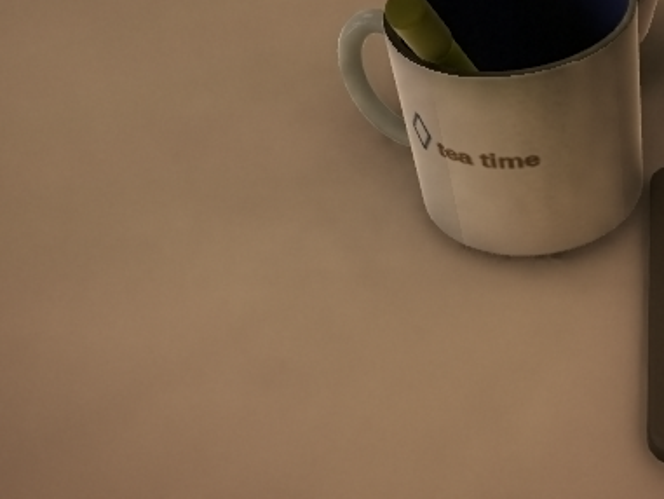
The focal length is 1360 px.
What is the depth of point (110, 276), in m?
0.580
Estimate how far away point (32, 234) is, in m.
0.607
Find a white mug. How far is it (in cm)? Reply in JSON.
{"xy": [572, 88], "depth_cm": 51.6}
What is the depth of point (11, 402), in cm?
52.4
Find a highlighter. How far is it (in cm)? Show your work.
Position in the image: (424, 39)
Endpoints: (413, 49), (445, 24)
Span in pixels = √((445 - 413)² + (49 - 24)²) = 41 px
Actual span ≈ 1.5 cm
Distance = focal length × actual span / span in pixels = 1360 × 1.5 / 41 = 49.8 cm
